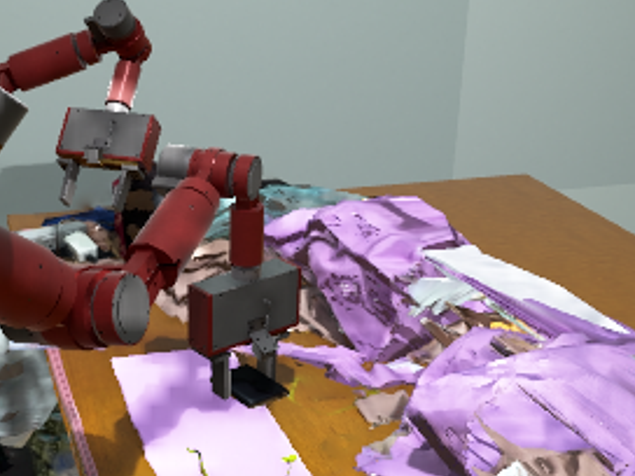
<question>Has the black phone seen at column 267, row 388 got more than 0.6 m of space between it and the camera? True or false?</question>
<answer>true</answer>
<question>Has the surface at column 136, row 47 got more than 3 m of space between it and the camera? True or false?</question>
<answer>false</answer>
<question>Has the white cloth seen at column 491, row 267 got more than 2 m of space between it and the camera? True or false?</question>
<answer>false</answer>
